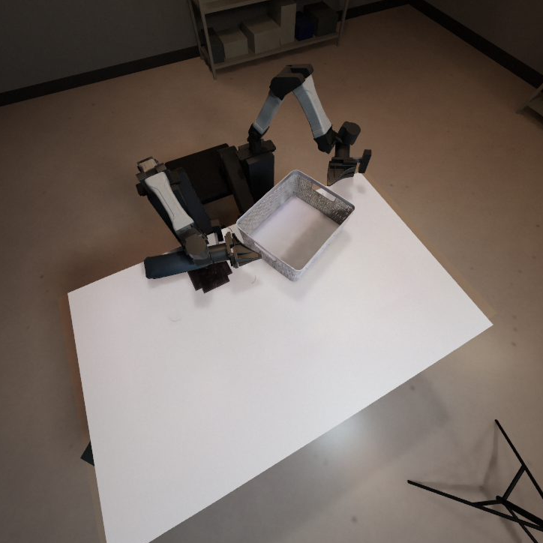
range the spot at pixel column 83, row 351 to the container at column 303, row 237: 0.83 m
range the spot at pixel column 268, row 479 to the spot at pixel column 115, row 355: 1.06 m
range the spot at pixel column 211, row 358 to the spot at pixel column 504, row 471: 1.69 m
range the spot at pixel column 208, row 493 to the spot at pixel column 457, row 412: 1.45 m
